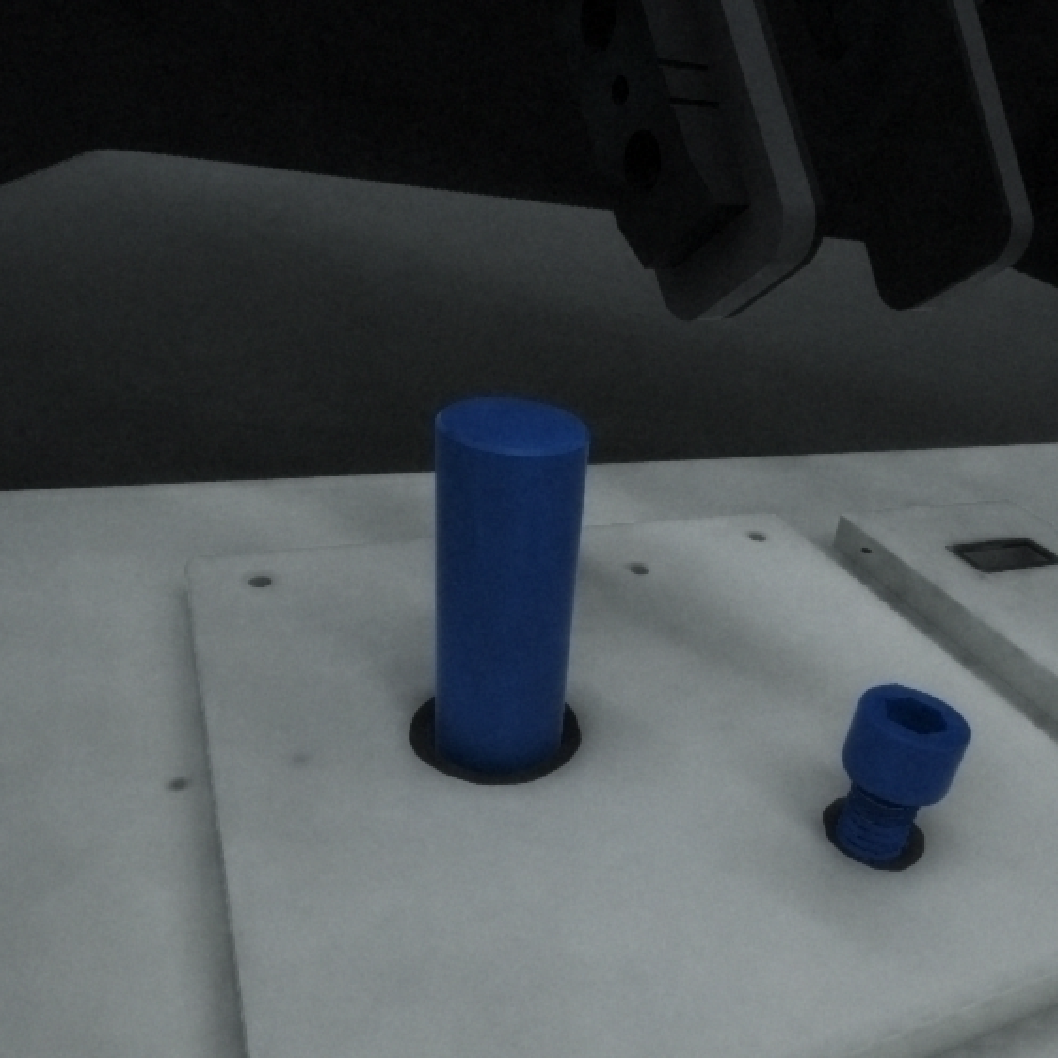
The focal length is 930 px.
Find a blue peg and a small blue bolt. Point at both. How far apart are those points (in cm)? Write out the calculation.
Blue peg: pixel (484, 671), depth ≈ 10.5 cm
Small blue bolt: pixel (893, 759), depth ≈ 9.9 cm
Difference in the image plane ≈ 4.6 cm
Depth difference = 10.5 − 9.9 = 0.6 cm
Total distance = √(difference in the image plane² + depth difference²) = √(4.6² + 0.6²) = 4.6 cm
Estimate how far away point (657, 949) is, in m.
0.09
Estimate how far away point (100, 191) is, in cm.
44.2
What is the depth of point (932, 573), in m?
0.18
